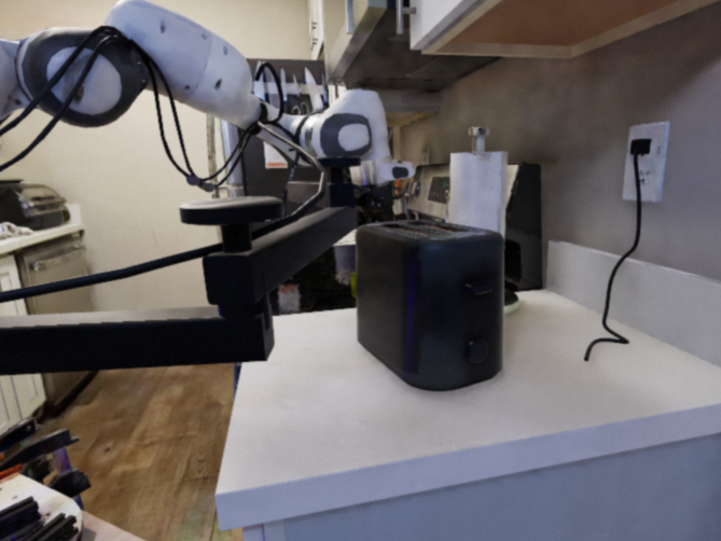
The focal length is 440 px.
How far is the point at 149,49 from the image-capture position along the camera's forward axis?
0.567m

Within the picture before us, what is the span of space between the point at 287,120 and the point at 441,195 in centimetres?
57.0

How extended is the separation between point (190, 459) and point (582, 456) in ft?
6.055

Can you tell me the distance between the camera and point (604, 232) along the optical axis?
79.1 centimetres

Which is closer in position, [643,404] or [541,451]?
[541,451]

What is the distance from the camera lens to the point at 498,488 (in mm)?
470

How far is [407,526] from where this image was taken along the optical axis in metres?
0.460

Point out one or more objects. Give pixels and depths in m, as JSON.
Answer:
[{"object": "black toaster", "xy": [457, 324], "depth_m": 0.518}]

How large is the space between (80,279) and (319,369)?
47.1 centimetres

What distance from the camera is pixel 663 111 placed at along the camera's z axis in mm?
643

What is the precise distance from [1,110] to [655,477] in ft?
2.918

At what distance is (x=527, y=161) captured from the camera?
1029 millimetres

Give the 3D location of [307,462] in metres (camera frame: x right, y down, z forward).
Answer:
(-0.049, 0.186, 0.424)

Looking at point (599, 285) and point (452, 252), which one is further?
point (599, 285)

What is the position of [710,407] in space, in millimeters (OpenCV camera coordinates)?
(402, 157, 472)

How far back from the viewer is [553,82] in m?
0.906

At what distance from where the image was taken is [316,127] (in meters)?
0.775
